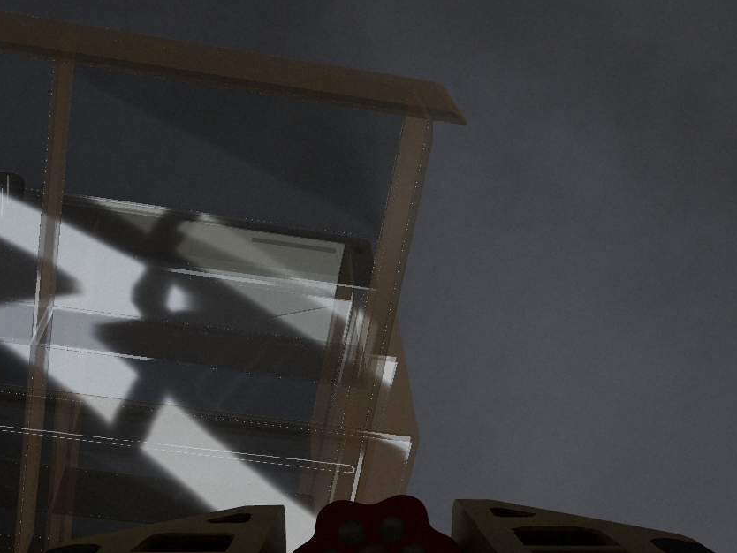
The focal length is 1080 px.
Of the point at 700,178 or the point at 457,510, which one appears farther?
the point at 700,178

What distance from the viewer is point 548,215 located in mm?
315

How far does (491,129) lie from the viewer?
30.3 cm

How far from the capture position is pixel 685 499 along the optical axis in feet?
1.193

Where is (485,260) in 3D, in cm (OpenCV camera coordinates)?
(3.5, -0.5, 32.0)

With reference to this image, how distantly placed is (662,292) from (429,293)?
0.071 m

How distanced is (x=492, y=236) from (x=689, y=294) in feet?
0.212

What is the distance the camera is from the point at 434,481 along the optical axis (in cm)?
35.4

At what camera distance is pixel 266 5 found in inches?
11.16

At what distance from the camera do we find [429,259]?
319 mm

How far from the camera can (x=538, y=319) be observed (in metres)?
0.330

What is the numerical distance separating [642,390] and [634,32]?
115 millimetres

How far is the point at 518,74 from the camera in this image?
0.972 feet

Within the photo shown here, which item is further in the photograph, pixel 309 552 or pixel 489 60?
pixel 489 60

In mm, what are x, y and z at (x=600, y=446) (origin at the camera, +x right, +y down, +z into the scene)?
(75, 55, 352)

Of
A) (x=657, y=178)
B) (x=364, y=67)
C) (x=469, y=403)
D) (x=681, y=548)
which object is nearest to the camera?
(x=681, y=548)

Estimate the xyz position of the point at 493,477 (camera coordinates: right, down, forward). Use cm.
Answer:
(4.1, 6.6, 35.5)

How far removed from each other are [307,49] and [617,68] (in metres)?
0.085

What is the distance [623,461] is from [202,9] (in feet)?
0.643

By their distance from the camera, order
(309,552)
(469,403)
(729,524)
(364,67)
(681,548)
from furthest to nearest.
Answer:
(729,524) > (469,403) > (364,67) > (309,552) > (681,548)

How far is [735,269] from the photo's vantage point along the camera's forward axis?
0.327 meters

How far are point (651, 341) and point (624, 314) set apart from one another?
14 millimetres

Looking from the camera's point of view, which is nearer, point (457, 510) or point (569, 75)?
point (457, 510)
